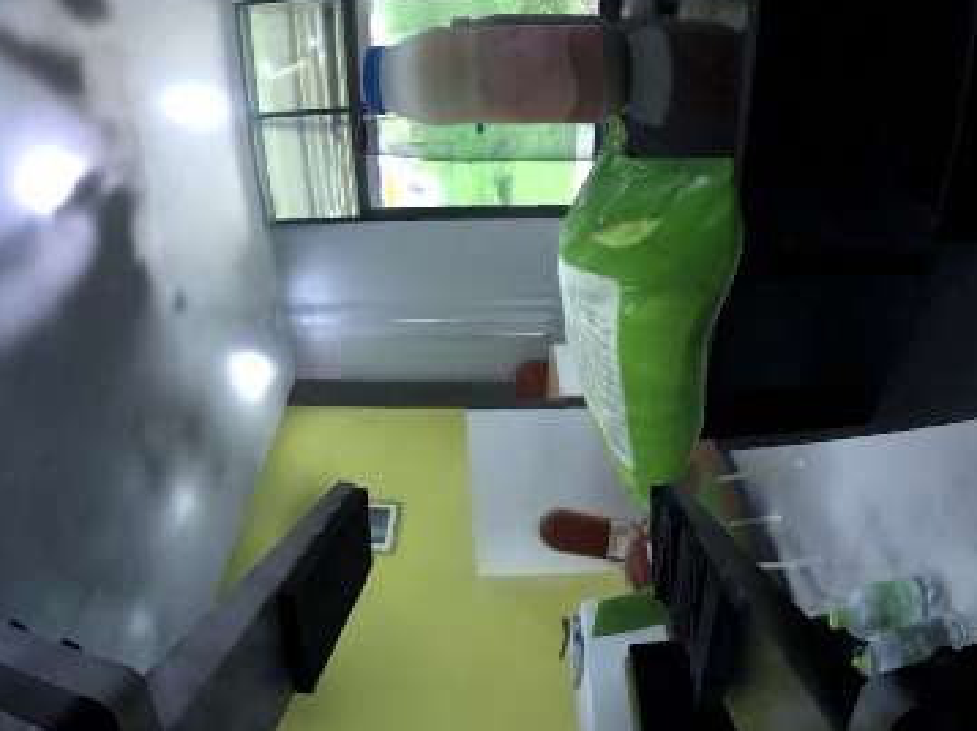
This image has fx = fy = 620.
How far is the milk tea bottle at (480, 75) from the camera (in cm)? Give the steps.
Actual span ≈ 15.2 cm
Edges: (379, 79), (632, 71)
Span in pixels = √((632 - 379)² + (79 - 71)²) = 253 px
Depth = focal length · actual span / span in pixels = 620 · 15.2 / 253 = 37.2 cm
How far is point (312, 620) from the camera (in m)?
0.081
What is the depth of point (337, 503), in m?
0.110
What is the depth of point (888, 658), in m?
1.181
